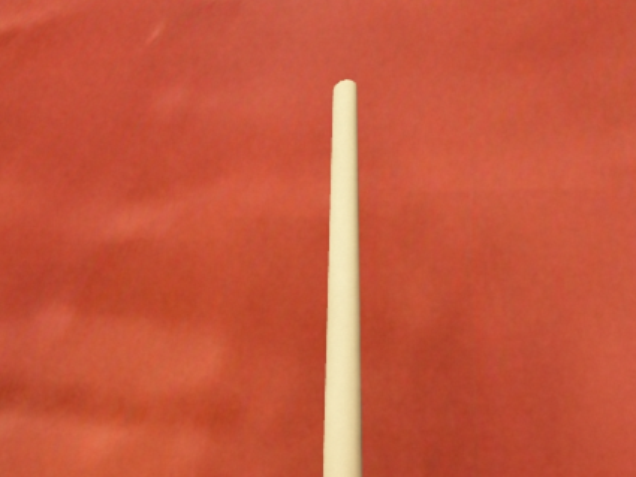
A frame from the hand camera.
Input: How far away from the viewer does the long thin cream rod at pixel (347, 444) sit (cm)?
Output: 11.6 cm.
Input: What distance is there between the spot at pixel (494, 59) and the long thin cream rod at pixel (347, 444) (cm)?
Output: 19.5 cm.
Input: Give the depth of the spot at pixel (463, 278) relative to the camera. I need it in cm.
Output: 20.5 cm.
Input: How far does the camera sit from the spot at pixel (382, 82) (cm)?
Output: 26.8 cm.
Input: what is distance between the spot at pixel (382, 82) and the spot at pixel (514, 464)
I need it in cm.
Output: 16.1 cm.
